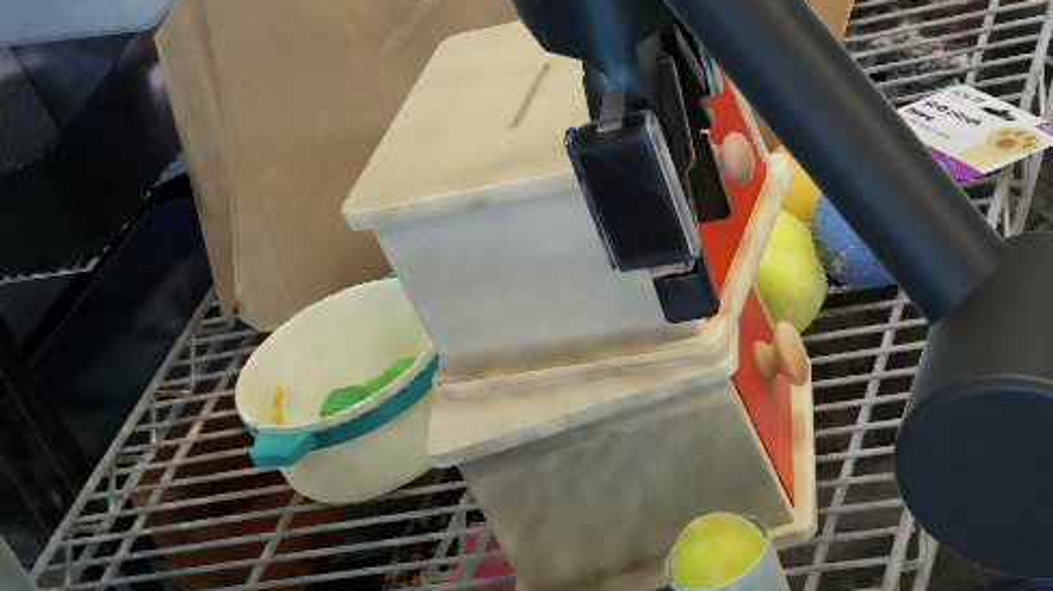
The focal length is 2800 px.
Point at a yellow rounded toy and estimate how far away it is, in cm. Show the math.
Location: (708, 561)
Opposite edges: (673, 551), (763, 551)
Size in the image = 763 - 673 = 90 px
Real size ≈ 3.8 cm
Distance = focal length * real size / size in the image = 2800 * 3.8 / 90 = 118.2 cm
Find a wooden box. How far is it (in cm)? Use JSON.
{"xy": [581, 479], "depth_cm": 128.8}
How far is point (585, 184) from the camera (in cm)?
101.6
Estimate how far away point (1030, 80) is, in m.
1.555
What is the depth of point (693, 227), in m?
1.034
